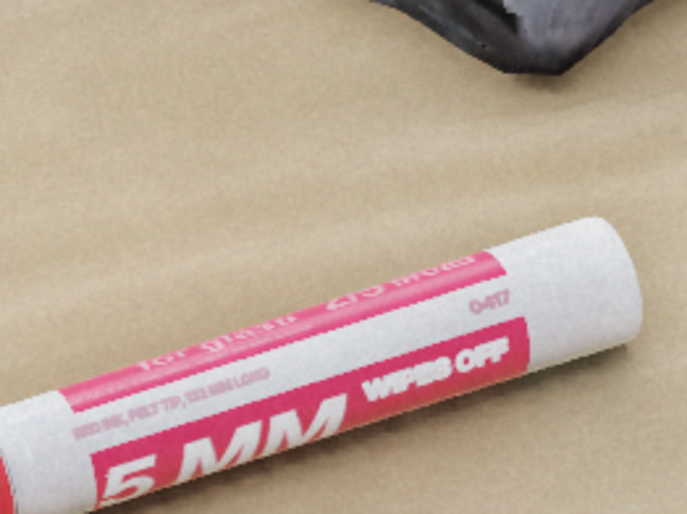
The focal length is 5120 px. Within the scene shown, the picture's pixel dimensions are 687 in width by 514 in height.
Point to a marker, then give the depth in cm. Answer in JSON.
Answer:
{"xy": [586, 279], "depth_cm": 70.0}

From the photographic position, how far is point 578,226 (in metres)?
0.71

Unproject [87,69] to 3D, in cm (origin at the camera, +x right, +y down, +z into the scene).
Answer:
(-3.7, -2.7, 74.3)

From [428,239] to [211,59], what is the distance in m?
0.05

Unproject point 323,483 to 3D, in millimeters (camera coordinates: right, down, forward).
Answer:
(-3, 31, 696)

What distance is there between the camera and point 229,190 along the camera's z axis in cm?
73.0

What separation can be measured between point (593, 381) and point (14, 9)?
4.17 inches

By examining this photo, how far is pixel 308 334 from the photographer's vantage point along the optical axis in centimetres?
69.0

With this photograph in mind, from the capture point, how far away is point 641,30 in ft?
2.48

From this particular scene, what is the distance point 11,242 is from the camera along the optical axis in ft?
2.36

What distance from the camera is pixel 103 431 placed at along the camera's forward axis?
67.8 centimetres

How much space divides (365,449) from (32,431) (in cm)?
5.0

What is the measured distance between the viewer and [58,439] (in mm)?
677

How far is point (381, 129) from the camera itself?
2.425 feet
